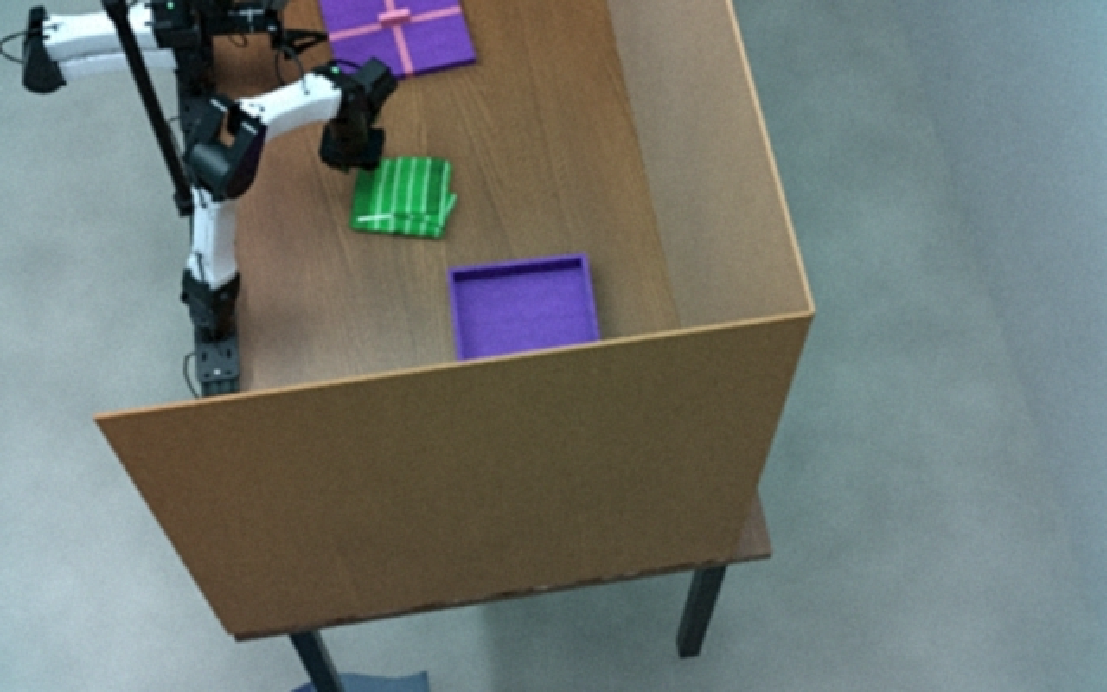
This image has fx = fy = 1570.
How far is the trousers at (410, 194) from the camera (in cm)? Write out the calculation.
Real size ~ 17.7 cm
Edges: (354, 189), (456, 199)
Size in the image = sqrt((456 - 354)**2 + (199 - 189)**2) = 102 px
Distance = focal length * real size / size in the image = 1570 * 17.7 / 102 = 272.4 cm
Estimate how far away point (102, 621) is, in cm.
314.8
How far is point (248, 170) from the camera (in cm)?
229.4
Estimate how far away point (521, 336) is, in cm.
260.9
